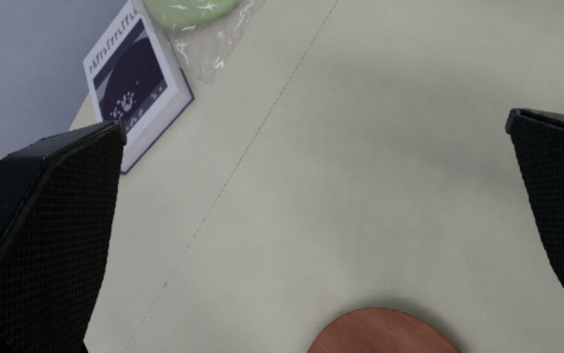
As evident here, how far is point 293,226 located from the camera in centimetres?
41.8

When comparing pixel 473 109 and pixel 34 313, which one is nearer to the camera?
pixel 34 313

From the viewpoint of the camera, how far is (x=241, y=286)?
1.439 feet

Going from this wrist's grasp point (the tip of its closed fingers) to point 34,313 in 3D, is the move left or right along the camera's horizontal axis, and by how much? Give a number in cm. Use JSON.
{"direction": "left", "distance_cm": 4.1}

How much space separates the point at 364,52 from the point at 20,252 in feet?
1.306

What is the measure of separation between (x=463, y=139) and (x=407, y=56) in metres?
0.095

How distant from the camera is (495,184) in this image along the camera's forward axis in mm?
318

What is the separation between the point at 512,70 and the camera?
0.331 meters

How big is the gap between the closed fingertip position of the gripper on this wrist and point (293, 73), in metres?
0.382

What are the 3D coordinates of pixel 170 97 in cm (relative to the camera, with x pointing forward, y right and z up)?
(54.8, -13.7, 9.6)

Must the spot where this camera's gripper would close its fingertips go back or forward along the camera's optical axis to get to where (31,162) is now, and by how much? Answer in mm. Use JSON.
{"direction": "back", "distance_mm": 32}

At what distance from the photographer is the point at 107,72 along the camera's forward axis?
66.7 cm

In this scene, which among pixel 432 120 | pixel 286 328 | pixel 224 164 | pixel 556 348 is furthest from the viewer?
pixel 224 164

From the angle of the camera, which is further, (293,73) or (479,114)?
(293,73)

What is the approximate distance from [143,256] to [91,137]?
1.618ft

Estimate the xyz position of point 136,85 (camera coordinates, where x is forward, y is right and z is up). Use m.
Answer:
(0.606, -0.197, 0.123)

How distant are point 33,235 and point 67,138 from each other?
0.024 metres

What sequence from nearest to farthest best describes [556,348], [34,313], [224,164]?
[34,313] → [556,348] → [224,164]

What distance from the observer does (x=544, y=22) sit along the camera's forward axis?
1.068 ft

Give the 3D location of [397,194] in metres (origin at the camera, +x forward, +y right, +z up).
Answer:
(0.362, 0.093, -0.015)

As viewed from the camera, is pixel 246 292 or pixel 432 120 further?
pixel 246 292

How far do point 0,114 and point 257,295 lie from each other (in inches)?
23.82

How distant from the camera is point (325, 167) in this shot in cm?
41.3

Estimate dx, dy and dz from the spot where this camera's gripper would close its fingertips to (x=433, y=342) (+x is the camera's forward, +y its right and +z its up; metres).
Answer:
(0.207, 0.095, -0.125)

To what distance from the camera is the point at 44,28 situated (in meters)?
0.739

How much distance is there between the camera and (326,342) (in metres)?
0.354

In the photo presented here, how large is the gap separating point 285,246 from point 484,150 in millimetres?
190
